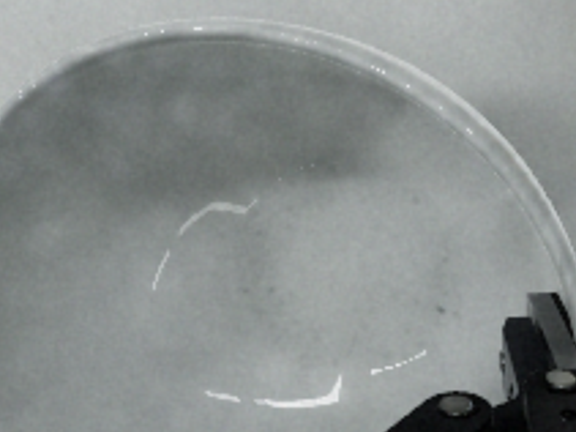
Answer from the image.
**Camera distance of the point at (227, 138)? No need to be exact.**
21 centimeters

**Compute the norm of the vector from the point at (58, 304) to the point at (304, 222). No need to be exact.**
7 centimeters

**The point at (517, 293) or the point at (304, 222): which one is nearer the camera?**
the point at (517, 293)

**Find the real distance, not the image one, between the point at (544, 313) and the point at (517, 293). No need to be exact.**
5 centimeters

